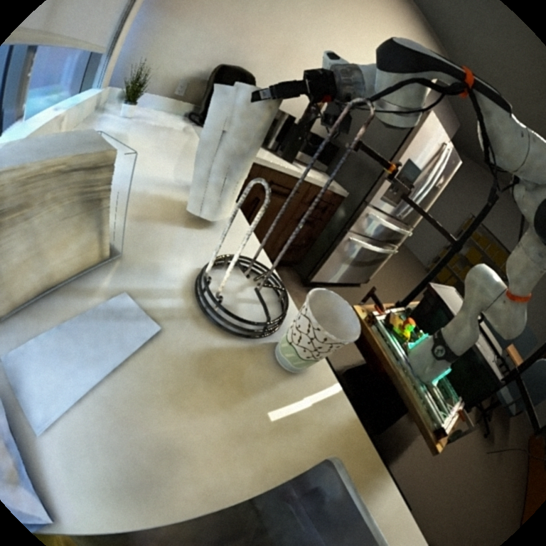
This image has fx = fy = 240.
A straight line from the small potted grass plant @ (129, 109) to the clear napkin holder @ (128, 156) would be 105.1 centimeters long.
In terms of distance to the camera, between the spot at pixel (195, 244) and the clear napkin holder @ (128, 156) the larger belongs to the spot at pixel (195, 244).
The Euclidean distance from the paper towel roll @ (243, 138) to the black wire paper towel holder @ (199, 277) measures 26.3 centimeters.
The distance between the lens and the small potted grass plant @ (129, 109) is 86.6 centimeters.
